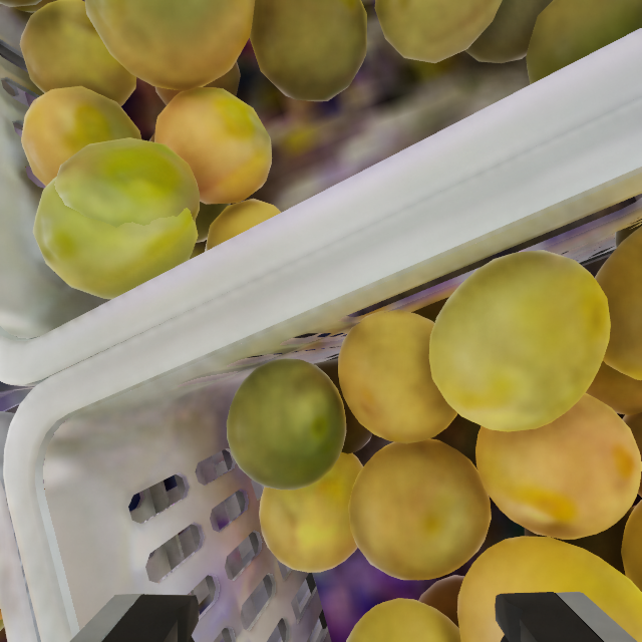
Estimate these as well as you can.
Point (440,575): less than 7 cm from camera?
(a) No (b) Yes
a

Which has the larger depth value, the green fruit near (297,423) or point (519,232)?
(a) the green fruit near (297,423) (b) point (519,232)
a

Who's farther from the camera here, point (547,442) or point (313,309)?
(a) point (313,309) (b) point (547,442)
b

Report the depth value at point (168,43).
(a) 10.2 cm (b) 15.6 cm (c) 6.7 cm (d) 4.4 cm
b

Tell me how far into the scene point (491,633) sits, measured from the camera.
(a) 12.4 cm (b) 5.9 cm
a

